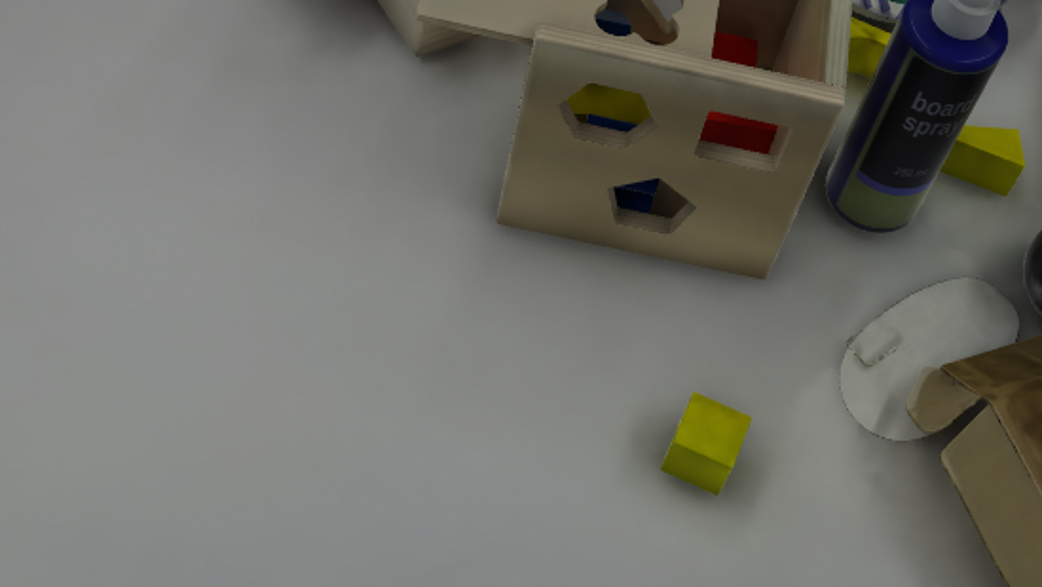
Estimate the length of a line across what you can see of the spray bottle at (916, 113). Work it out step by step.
Physical size ~ 5.0 cm
Edges: (865, 90), (960, 134)
Apparent size = sqrt((960 - 865)**2 + (134 - 90)**2) = 105 px
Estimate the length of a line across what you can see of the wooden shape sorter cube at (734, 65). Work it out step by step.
Physical size ~ 13.9 cm
Edges: (537, 24), (846, 89)
Apparent size = sqrt((846 - 537)**2 + (89 - 24)**2) = 316 px
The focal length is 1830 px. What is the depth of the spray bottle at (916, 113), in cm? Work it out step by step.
Depth = focal length * physical size / apparent size = 1830 * 5.0 / 105 = 87.1 cm
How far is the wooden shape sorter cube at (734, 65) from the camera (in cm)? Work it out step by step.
Depth = focal length * physical size / apparent size = 1830 * 13.9 / 316 = 80.5 cm
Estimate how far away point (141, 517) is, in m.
0.798
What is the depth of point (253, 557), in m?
0.797
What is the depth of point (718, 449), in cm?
83.1
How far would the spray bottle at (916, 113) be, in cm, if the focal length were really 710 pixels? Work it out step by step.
Depth = focal length * physical size / apparent size = 710 * 5.0 / 105 = 33.8 cm
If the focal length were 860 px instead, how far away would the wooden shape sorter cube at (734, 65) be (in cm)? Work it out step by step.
Depth = focal length * physical size / apparent size = 860 * 13.9 / 316 = 37.8 cm
